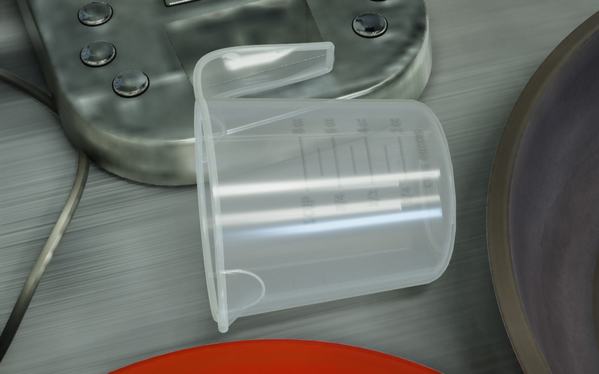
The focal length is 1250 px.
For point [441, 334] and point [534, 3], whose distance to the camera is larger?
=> point [534, 3]
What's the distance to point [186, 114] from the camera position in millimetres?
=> 506 millimetres
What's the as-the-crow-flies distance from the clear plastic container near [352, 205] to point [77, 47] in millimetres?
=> 172 millimetres
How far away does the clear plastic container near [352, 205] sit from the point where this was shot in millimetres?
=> 423 millimetres
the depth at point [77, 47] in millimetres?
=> 534 millimetres
